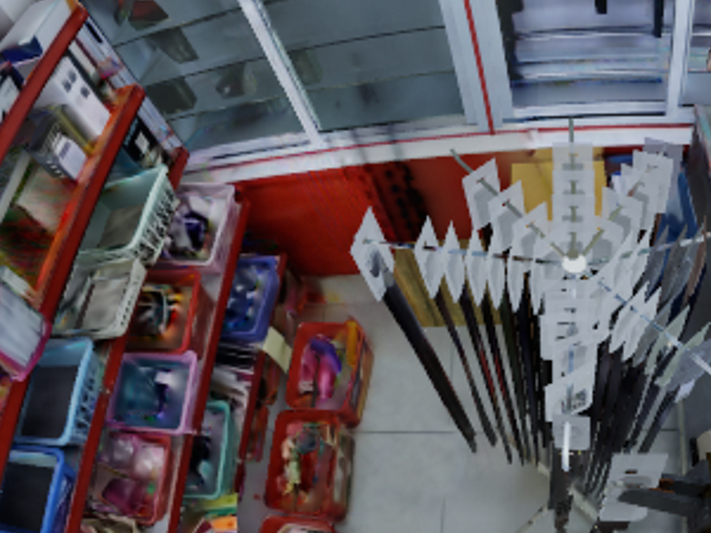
Question: When you look at this picture and think about how far things are from the camera, which would you say is nearer, the point at (x=399, y=297) or the dark belt at (x=607, y=524)?
Answer: dark belt at (x=607, y=524)

Question: When you look at this picture and think about how far things are from the camera, which would you say is nearer, the point at (x=484, y=370) or the point at (x=34, y=420)?
Answer: point at (x=484, y=370)

Question: When you look at this picture and think about how far things are from the camera, which would you say is nearer, the point at (x=133, y=103) or the point at (x=697, y=448)?
Answer: point at (x=697, y=448)

